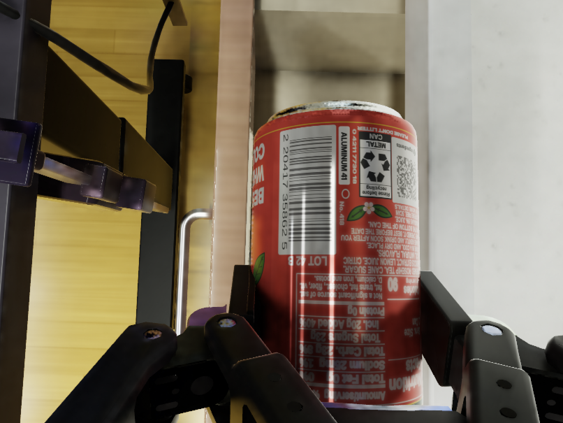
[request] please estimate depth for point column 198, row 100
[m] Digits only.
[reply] 1.092
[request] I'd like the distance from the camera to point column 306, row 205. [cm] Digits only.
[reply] 14.0
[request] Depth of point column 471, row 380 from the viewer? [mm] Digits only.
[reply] 100
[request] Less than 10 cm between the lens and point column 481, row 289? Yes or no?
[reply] no
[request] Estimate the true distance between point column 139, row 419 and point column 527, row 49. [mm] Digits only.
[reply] 230
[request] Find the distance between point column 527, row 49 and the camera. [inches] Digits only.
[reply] 9.0
